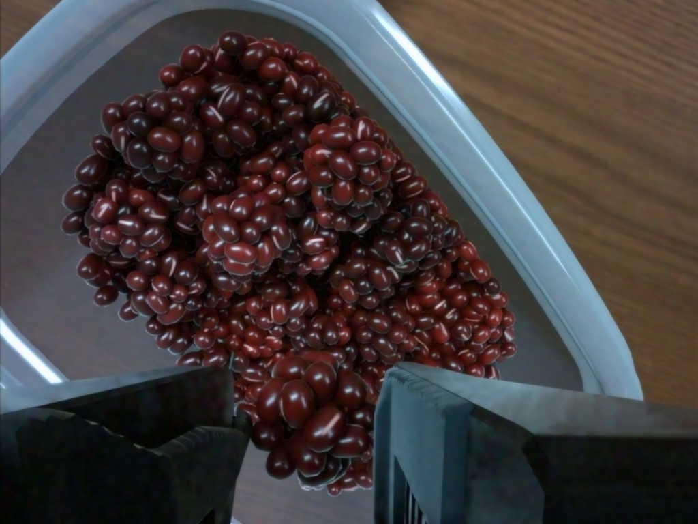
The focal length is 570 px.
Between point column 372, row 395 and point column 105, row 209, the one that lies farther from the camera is point column 372, row 395.
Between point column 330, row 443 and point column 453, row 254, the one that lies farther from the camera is point column 453, row 254.
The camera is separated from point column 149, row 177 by 5.4 inches.
